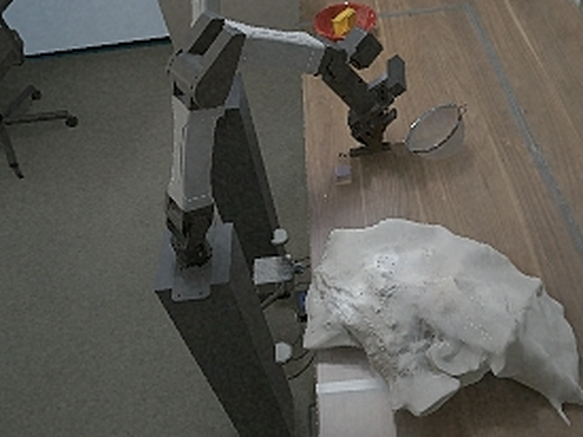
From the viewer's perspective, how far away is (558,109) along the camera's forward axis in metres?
1.217

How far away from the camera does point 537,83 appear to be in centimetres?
127.9

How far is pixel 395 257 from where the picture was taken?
92.0 centimetres

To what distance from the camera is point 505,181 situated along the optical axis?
111.2 cm

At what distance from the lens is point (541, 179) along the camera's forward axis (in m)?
1.102

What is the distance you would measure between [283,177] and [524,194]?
143.0 centimetres

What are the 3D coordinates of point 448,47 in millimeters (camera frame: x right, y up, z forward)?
(396, 430, 1411)

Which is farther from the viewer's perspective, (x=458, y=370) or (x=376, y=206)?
(x=376, y=206)

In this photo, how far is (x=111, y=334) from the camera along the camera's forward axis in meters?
2.061

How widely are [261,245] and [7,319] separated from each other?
3.468 feet

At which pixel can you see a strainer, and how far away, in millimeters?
(425, 141), 1200 millimeters

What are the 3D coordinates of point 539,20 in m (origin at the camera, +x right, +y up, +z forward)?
(0.639, 0.510, 1.431)

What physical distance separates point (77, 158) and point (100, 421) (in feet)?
4.268

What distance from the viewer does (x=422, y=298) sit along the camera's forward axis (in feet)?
2.817

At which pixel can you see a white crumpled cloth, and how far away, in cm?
(448, 300), 83.8 cm

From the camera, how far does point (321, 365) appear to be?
0.929 m

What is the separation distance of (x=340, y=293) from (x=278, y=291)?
71.0 centimetres

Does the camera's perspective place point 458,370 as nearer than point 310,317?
Yes

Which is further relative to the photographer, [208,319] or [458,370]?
[208,319]
